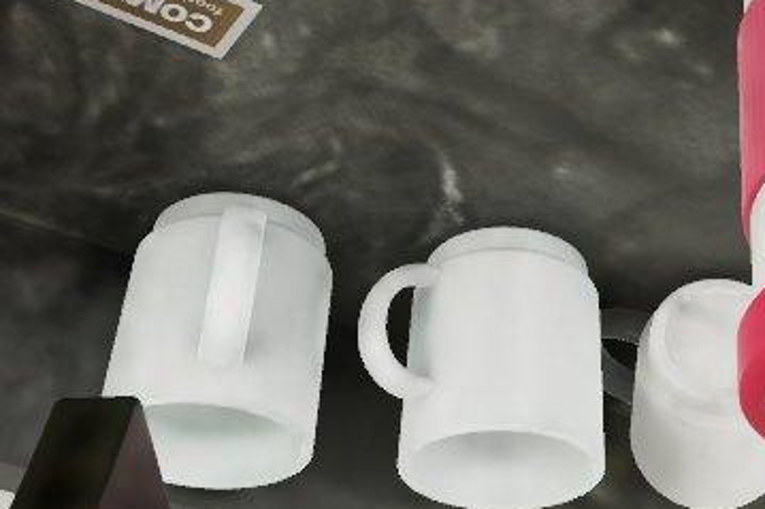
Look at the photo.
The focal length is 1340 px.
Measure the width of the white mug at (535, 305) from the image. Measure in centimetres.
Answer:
To grasp the white mug at (535, 305), the gripper must open about 8.9 centimetres.
